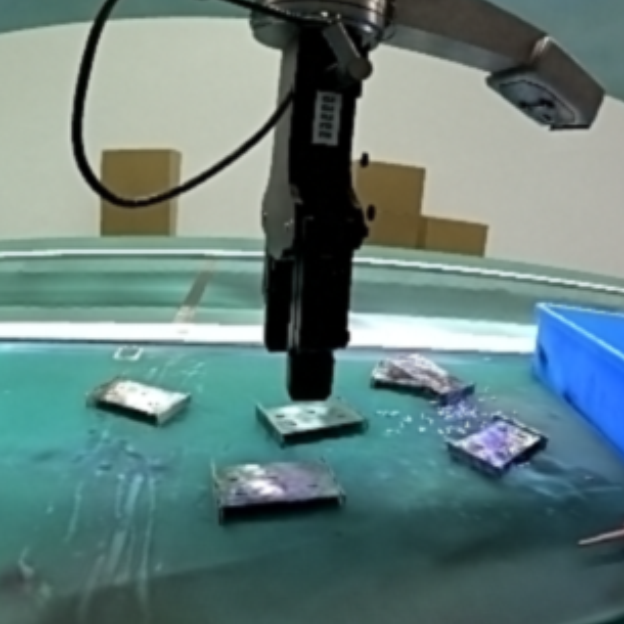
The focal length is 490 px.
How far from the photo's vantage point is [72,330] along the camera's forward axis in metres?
0.456

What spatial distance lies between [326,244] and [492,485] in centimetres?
17.2

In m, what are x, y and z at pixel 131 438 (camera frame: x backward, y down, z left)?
(-0.283, 0.076, 0.112)

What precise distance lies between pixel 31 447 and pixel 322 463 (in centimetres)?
17.9

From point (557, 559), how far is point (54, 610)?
22.6cm

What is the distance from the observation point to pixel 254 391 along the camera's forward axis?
366 mm

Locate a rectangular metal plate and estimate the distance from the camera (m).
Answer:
[242,487], 0.228 m

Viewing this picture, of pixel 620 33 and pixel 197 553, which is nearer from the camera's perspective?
pixel 197 553

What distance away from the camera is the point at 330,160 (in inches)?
7.34

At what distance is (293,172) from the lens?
182 millimetres

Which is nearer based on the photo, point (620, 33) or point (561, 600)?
point (561, 600)

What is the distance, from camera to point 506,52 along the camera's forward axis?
194 millimetres

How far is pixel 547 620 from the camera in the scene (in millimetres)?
156

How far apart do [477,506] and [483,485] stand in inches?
0.88

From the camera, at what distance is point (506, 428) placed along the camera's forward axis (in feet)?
1.015

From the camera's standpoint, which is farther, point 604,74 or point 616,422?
point 604,74

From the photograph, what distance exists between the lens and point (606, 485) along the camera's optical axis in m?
0.257

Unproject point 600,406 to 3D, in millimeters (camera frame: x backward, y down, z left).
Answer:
(-328, 67, -222)
